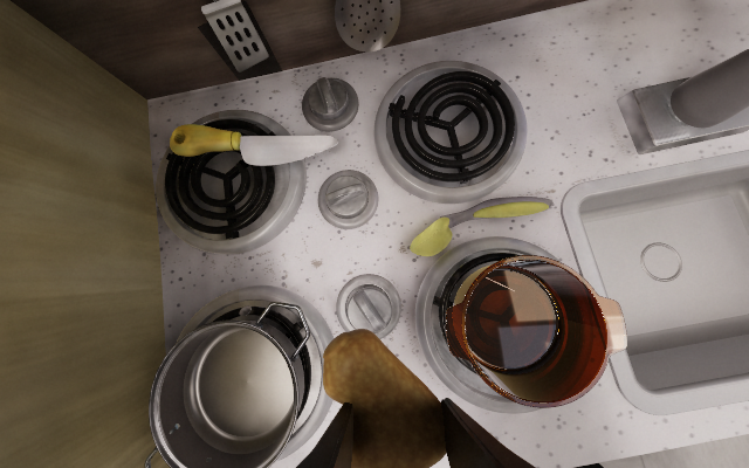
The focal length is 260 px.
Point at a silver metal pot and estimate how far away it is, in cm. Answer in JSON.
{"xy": [227, 406], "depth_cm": 18.8}
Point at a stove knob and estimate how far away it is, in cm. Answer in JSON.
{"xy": [371, 312], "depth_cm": 19.2}
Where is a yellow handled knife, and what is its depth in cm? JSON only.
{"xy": [187, 135], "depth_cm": 21.0}
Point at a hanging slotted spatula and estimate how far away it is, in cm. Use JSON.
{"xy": [218, 7], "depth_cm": 18.0}
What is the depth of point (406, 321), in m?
0.21
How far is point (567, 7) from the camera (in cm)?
24.8
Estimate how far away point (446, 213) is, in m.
0.22
